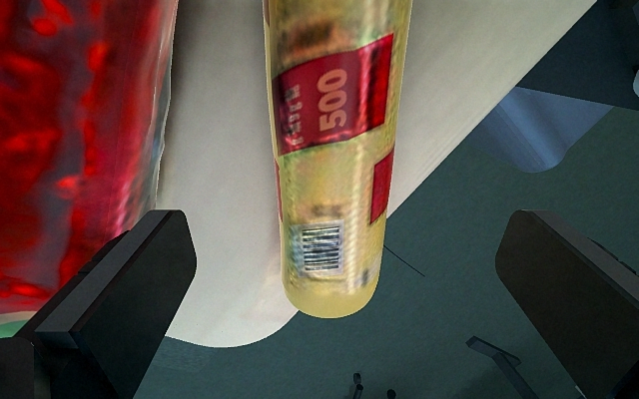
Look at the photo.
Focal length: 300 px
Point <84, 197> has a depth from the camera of 0.098 metres.
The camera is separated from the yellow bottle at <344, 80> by 0.104 metres.
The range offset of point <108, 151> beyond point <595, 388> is 0.041 metres.
